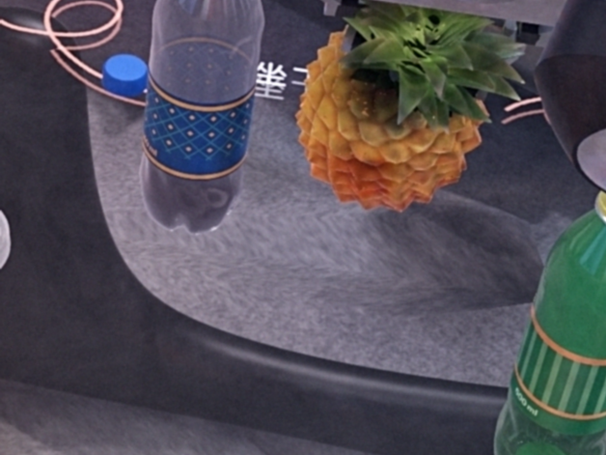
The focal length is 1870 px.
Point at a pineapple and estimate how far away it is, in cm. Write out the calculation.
Position in the image: (405, 90)
Edge pixels: (328, 43), (468, 151)
Size in the image = sqrt((468 - 328)^2 + (151 - 43)^2) = 177 px
Actual size: about 9.3 cm
Distance = focal length * actual size / size in the image = 1870 * 9.3 / 177 = 98.3 cm
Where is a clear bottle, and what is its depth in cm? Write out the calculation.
Position in the image: (219, 86)
Edge pixels: (148, 65), (256, 79)
Size in the image = sqrt((256 - 148)^2 + (79 - 65)^2) = 109 px
Actual size: about 6.3 cm
Distance = focal length * actual size / size in the image = 1870 * 6.3 / 109 = 108.1 cm
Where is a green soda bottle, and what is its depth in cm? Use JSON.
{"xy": [586, 272], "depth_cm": 95.4}
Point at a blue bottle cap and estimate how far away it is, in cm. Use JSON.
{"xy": [120, 81], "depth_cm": 125.0}
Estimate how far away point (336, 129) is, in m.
0.97
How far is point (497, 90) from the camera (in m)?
0.91
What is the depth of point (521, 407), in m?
1.03
